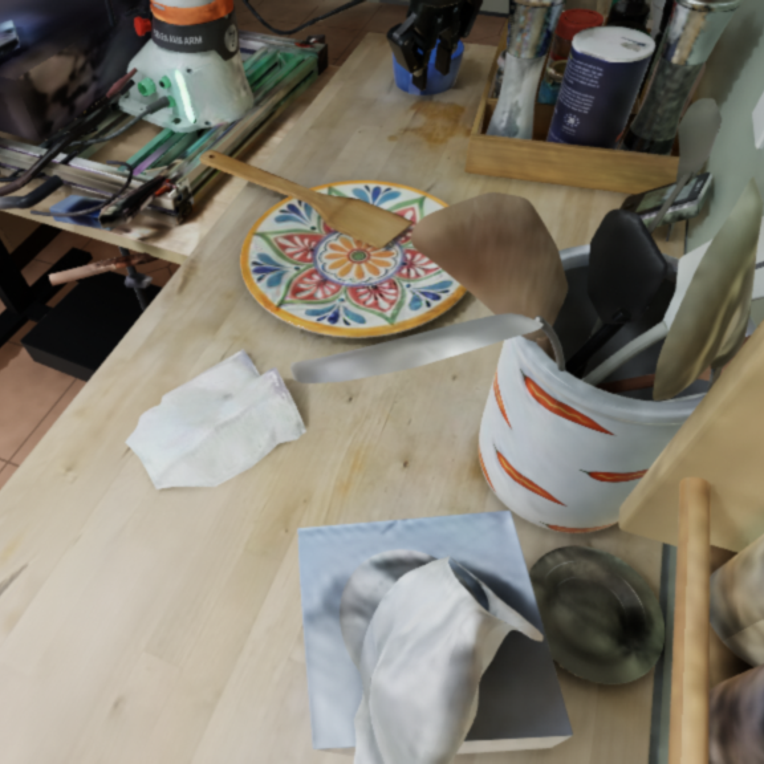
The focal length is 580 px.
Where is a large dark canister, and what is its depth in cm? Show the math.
Position in the image: (596, 86)
Edges: (562, 78), (636, 97)
Span in the image = √((636 − 562)² + (97 − 78)²) = 76 px
Physical span ≈ 8.5 cm
Depth = focal length × physical span / span in the image = 580 × 8.5 / 76 = 64.9 cm
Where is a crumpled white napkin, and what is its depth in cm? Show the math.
Position in the image: (231, 434)
Edges: (144, 467), (285, 385)
Span in the image = √((285 − 144)² + (467 − 385)²) = 163 px
Physical span ≈ 14.3 cm
Depth = focal length × physical span / span in the image = 580 × 14.3 / 163 = 50.9 cm
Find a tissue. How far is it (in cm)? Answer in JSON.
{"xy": [423, 655], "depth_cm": 21.4}
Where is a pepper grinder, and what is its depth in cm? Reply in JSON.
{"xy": [658, 137], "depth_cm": 69.1}
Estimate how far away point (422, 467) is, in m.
0.500
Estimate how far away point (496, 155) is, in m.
0.730
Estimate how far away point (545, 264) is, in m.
0.299
